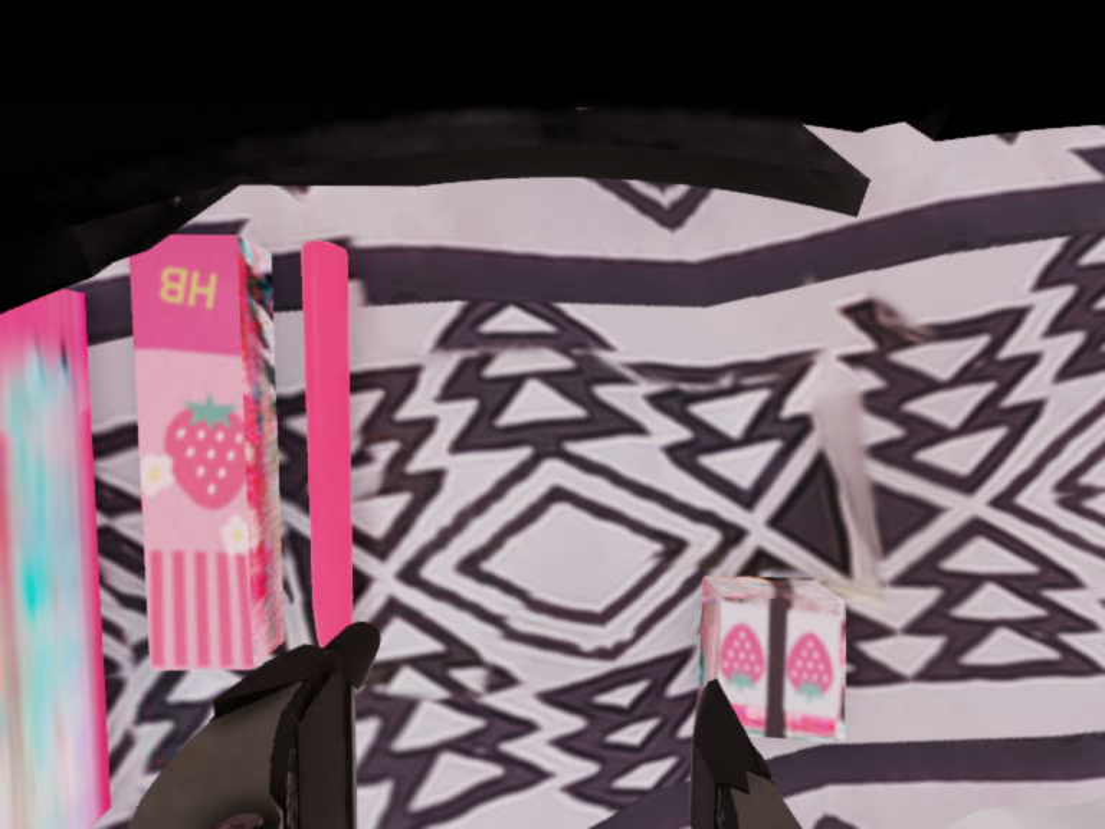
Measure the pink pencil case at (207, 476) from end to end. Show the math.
Actual size: about 17.0 cm
Edges: (199, 234), (215, 669)
Size in pixels = sqrt((215 - 199)^2 + (669 - 234)^2) = 435 px
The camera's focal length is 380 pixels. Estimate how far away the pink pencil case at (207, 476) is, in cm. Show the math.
Distance from the camera = focal length * actual size / size in pixels = 380 * 17.0 / 435 = 14.9 cm
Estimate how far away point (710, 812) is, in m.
0.078
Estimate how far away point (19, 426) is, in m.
0.142
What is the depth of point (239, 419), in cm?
14.8
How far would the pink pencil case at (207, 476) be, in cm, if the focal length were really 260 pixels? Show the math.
Distance from the camera = focal length * actual size / size in pixels = 260 * 17.0 / 435 = 10.2 cm
